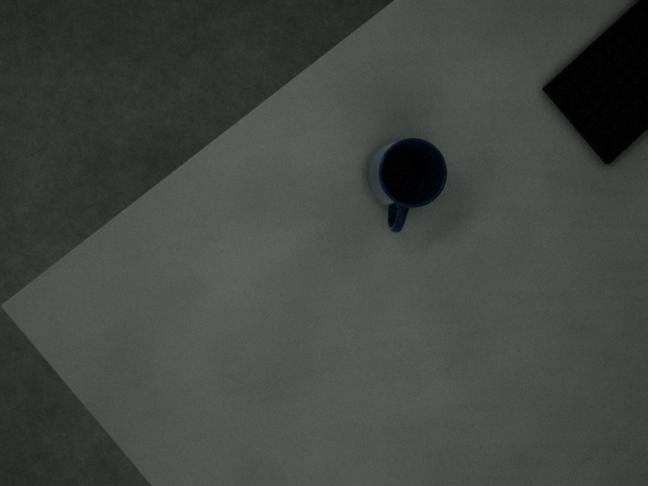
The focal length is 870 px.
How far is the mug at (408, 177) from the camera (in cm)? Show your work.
Actual size ~ 7.9 cm
Edge pixels: (392, 143), (422, 205)
Size in pixels = sqrt((422 - 392)**2 + (205 - 143)**2) = 69 px
Distance = focal length * actual size / size in pixels = 870 * 7.9 / 69 = 99.6 cm
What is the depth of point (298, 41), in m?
1.792
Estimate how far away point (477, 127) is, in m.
1.106
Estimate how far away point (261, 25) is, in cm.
178.2
